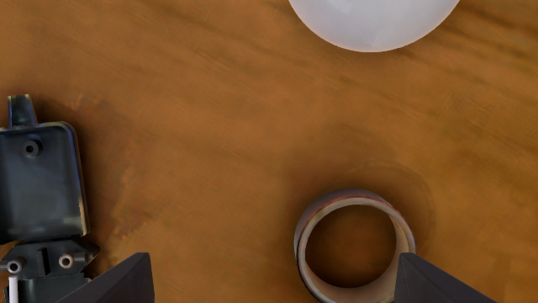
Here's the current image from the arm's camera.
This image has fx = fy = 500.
**Question:** Is the gripper lined up with the tape roll at (317,286) to within 30 millimeters? Write 1 for yes and 0 for no.
**Answer:** 0

**Question:** Is the gripper lined up with the spot at pixel (425,252) to within 40 millimeters? Write 1 for yes and 0 for no.
**Answer:** 0

**Question:** Is the gripper lined up with the spot at pixel (326,236) to within 20 millimeters? Write 1 for yes and 0 for no.
**Answer:** 0

**Question:** How far left or right should I steer the arm to line up with the spot at pixel (12,7)?
**Answer:** Left by 97 millimeters

**Question:** Does pointing the jaws straight at the spot at pixel (12,7) require an upward or a downward shift in the gripper camera image?
**Answer:** Up

**Question:** How far is the spot at pixel (425,252) in front of your fingers, counting only the direction they point?
**Answer:** 68 millimeters

